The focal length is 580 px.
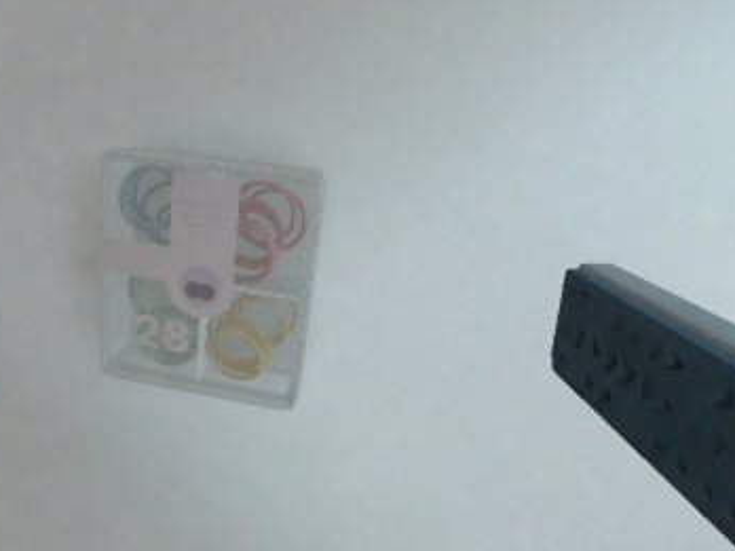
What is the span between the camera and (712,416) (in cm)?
7.3

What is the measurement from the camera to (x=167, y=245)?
0.539 ft

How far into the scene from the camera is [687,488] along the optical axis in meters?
0.078

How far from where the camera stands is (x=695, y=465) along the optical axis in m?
0.076

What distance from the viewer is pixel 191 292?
169mm

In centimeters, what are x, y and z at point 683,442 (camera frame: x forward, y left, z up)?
(7.8, -3.5, -1.9)

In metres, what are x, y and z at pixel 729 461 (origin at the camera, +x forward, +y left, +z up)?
(0.071, -0.036, -0.019)

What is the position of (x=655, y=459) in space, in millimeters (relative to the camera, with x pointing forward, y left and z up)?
(83, -34, -23)

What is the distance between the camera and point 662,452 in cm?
8.2

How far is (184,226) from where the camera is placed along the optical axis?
6.39 inches

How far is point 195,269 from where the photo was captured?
0.167m

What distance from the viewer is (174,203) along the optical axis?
0.160 meters
